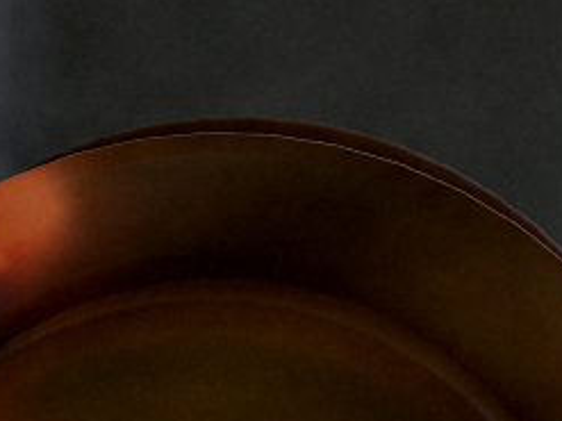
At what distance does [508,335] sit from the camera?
71 millimetres

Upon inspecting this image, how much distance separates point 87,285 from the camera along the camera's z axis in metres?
0.07

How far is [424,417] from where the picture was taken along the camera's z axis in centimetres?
6.1

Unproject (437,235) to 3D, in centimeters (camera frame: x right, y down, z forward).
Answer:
(0.8, 0.1, 7.2)

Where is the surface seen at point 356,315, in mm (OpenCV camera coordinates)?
(4, 5, 67)

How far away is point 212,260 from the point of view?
0.07m

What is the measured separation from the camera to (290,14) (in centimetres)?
30.2

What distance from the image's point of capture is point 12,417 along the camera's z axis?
0.06m

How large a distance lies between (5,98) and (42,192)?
233 mm

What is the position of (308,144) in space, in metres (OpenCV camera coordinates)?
(0.001, -0.004, 0.074)

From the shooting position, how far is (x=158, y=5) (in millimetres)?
302

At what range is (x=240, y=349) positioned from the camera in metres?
0.06

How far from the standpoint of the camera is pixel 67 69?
30.0 cm

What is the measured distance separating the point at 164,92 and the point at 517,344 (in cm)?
23.4
